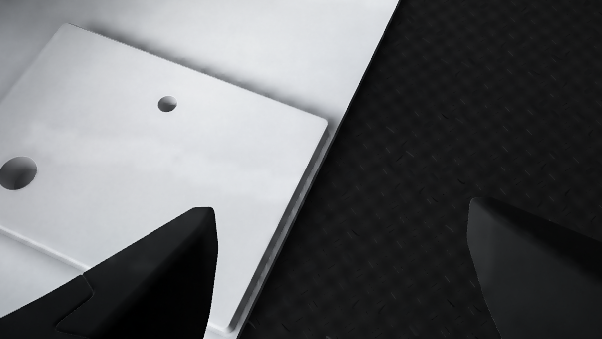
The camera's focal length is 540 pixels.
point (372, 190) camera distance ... 26.2 cm
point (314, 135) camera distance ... 25.2 cm
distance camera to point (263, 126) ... 25.5 cm
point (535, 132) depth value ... 27.1 cm
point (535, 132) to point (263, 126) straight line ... 13.9 cm
